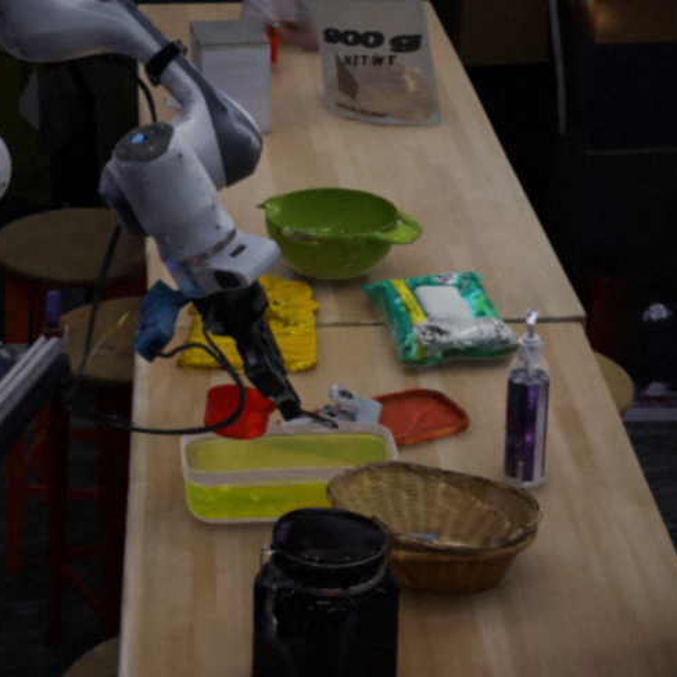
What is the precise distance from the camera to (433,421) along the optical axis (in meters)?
2.528

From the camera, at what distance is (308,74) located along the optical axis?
3.788 m

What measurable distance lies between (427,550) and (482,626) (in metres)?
0.095

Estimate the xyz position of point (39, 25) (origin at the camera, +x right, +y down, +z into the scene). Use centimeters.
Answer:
(-32.2, -33.7, 223.4)

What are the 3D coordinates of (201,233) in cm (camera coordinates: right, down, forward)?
(-14.4, -11.0, 217.7)

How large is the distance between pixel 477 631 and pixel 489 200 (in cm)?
123.8

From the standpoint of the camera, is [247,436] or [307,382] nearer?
[247,436]

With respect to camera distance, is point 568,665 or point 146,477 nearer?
point 568,665

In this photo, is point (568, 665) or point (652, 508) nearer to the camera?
point (568, 665)

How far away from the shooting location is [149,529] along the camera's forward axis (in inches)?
89.82

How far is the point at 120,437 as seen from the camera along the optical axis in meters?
3.432

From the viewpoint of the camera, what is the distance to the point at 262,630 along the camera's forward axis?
1.940m

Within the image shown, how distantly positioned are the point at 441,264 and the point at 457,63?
0.963 metres

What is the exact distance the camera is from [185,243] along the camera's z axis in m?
2.178

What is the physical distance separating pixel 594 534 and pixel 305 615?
50.6cm

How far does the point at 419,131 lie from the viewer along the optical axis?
351.2 cm

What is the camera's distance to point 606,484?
7.836ft
